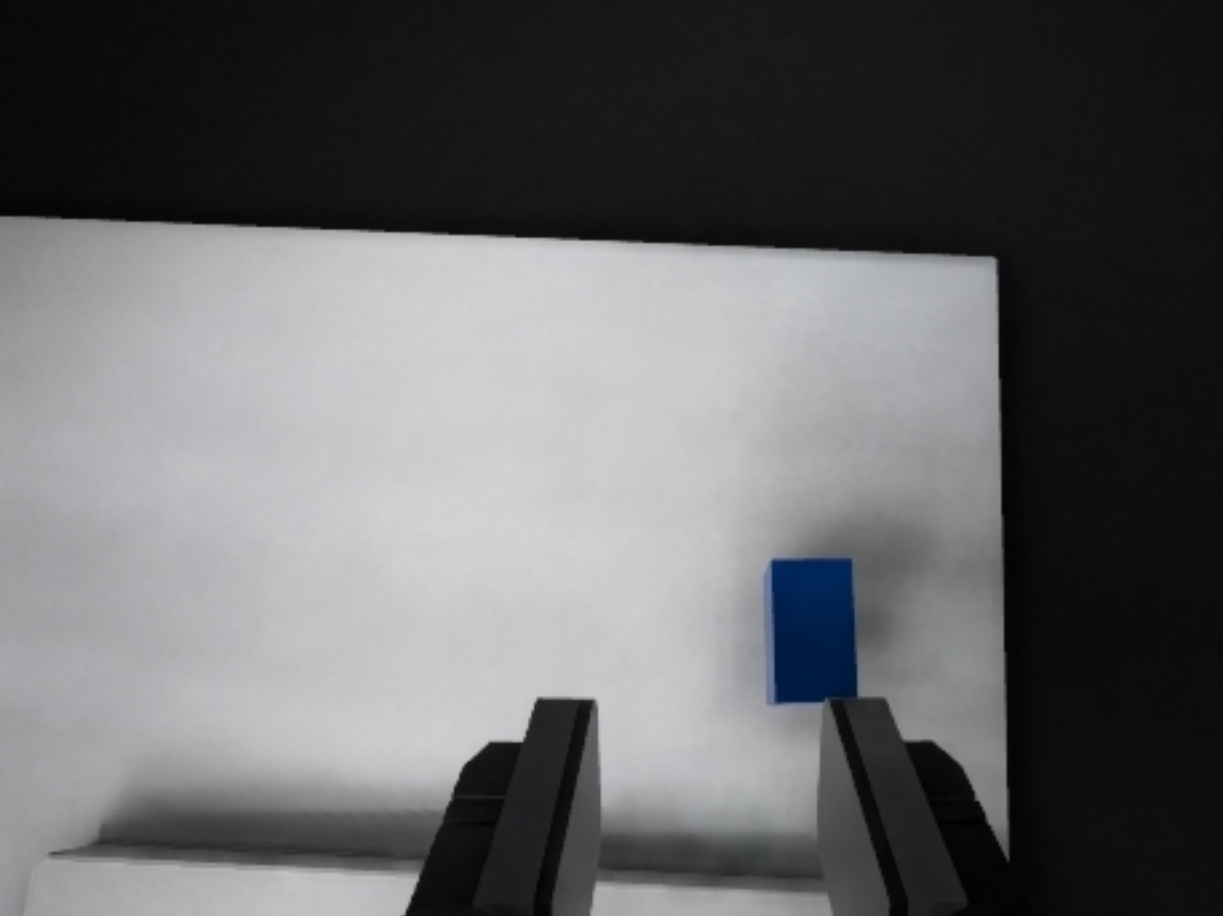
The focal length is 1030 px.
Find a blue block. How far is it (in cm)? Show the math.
Position in the image: (807, 599)
Opposite edges: (810, 558), (810, 704)
Apparent span = 704 - 558 = 146 px
Physical span: about 2.1 cm
Depth = focal length * physical span / apparent span = 1030 * 2.1 / 146 = 14.8 cm
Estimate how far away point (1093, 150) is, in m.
0.203
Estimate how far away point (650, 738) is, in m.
0.173
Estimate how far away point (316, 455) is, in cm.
18.4
